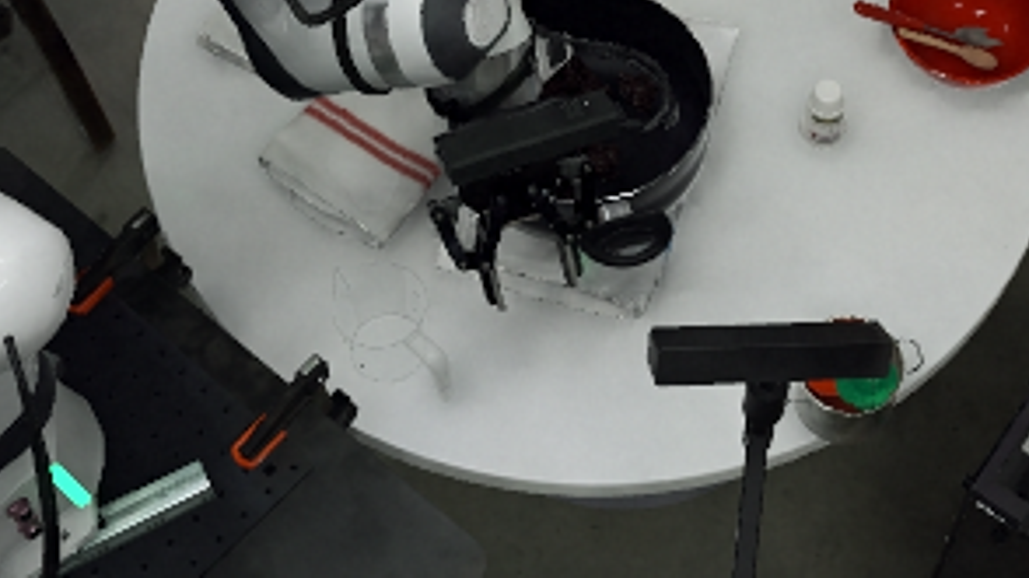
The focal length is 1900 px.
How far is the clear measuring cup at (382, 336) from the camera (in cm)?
158.3
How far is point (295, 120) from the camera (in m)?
1.798
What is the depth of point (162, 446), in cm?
148.3
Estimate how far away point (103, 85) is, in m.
2.634
